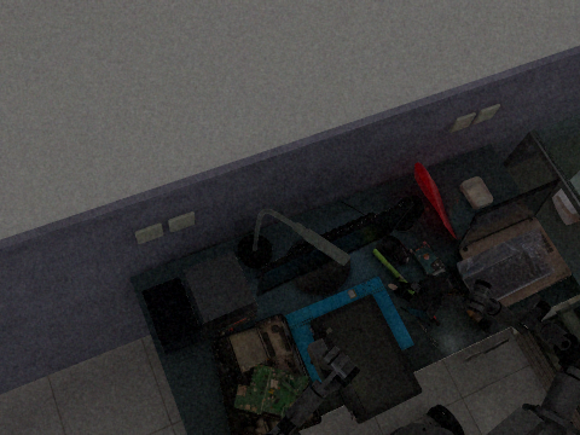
Checking: how far is the black screen panel at <354, 399> from my camera right now, in feet? Answer in JSON.
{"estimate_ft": 6.5}
How far would I have to move to get from the black screen panel at <354, 399> to the dark navy box at <172, 301> in a straight line, in feet? Answer in JSON.
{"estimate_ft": 2.2}
Checking: how far is the green motherboard at <262, 394> from my camera right now, in feet? Answer in JSON.
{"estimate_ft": 6.4}
Which would the camera see as farther away: the dark navy box at <172, 301> or the small rounded block at <479, 201>? Answer in JSON.
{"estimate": "small rounded block"}
Could you estimate how far the desk lamp at <253, 247> is from the camera, in feet? Answer in JSON.
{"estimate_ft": 7.0}
Depth estimate for the grey box at <230, 294>, please. Report lengths in feet. Answer in JSON.
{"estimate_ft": 6.4}
Order the spot at <40, 354> and the spot at <428, 296> by distance to the camera: which is closest? Answer in JSON.
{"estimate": "spot at <428, 296>"}
